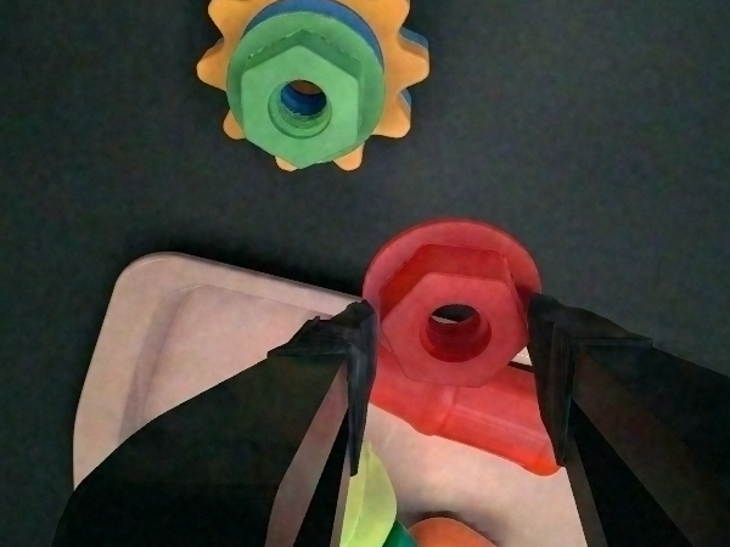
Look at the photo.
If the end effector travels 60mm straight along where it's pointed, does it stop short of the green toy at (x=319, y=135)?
no
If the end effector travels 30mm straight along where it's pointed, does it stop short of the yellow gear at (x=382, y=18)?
yes
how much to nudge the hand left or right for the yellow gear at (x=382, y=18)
Just about 14mm left.
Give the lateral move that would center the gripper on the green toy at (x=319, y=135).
26mm left or so.
